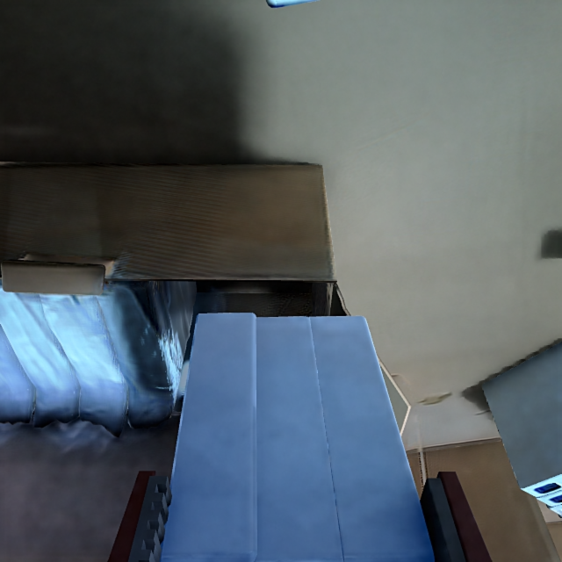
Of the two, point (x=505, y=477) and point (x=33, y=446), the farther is point (x=505, y=477).
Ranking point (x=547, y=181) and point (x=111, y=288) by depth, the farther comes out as point (x=547, y=181).
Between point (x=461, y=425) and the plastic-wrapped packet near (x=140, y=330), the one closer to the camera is the plastic-wrapped packet near (x=140, y=330).
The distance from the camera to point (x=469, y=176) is 10.1 inches.
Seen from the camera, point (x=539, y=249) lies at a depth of 11.4 inches.
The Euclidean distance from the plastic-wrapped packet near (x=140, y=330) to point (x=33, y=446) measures 3.4 inches.
